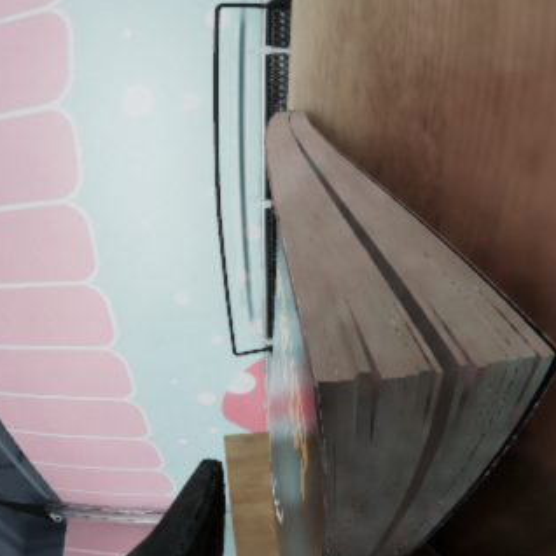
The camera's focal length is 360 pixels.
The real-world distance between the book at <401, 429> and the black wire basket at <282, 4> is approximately 31.0 cm.
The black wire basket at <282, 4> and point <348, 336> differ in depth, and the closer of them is point <348, 336>.
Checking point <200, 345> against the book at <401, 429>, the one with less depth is the book at <401, 429>.
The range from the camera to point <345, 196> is 4.6 cm.
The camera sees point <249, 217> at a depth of 38.2 cm.
